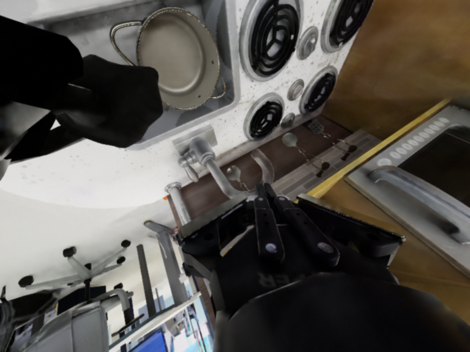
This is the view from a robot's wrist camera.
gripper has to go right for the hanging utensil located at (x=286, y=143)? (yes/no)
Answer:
Yes.
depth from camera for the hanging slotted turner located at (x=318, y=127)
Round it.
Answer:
Around 16 in.
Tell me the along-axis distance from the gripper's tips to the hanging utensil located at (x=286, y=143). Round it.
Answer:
Around 10 in.
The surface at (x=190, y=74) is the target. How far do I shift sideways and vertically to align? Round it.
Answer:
Left: 5 in and up: 7 in.
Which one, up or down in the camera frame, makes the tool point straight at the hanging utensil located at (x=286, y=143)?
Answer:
Up.
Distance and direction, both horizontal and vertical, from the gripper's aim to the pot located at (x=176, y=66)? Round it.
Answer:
Left: 6 in and up: 7 in.
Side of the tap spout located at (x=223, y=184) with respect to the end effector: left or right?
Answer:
Left.
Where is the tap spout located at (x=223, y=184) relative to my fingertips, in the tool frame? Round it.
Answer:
Left: 2 in, down: 1 in and forward: 3 in.
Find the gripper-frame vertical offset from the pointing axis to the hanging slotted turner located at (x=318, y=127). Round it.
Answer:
Up: 3 in.
